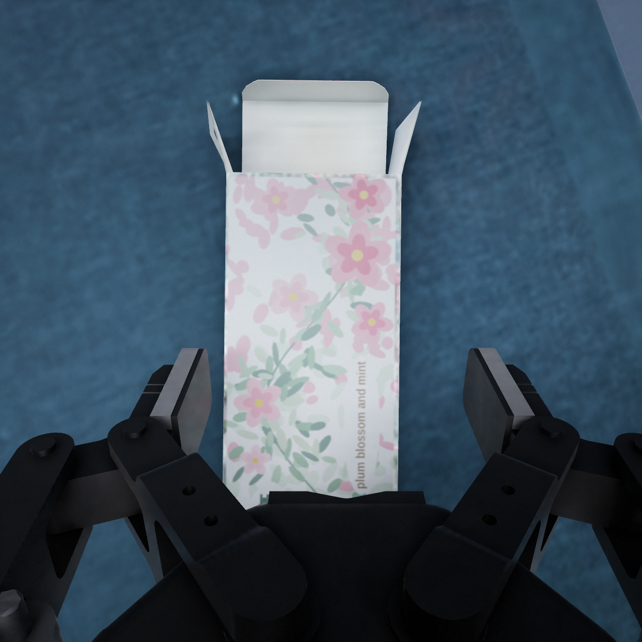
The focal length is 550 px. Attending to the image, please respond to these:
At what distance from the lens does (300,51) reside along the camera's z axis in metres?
0.227

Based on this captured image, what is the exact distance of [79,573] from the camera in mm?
226

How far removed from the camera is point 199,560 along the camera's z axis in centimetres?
8.7

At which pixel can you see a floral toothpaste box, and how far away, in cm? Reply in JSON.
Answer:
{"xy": [314, 371], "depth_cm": 18.3}

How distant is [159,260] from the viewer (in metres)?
0.226

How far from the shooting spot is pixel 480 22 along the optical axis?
22.8 cm

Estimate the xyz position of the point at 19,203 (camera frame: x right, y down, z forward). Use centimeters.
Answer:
(-12.3, -4.8, 22.6)

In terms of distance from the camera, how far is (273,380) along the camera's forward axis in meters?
0.183

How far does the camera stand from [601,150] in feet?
0.748

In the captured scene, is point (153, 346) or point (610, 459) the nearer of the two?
point (610, 459)

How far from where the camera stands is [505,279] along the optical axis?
0.228 metres

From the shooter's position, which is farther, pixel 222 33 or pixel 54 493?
pixel 222 33

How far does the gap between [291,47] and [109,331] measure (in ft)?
0.453

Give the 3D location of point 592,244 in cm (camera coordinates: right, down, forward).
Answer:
(11.2, -3.1, 22.8)

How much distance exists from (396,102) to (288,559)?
7.62 inches

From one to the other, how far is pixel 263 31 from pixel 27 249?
0.429 feet

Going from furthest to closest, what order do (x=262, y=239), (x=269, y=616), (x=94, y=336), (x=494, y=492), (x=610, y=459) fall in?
(x=94, y=336)
(x=262, y=239)
(x=610, y=459)
(x=494, y=492)
(x=269, y=616)

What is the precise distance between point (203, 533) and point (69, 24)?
0.726ft
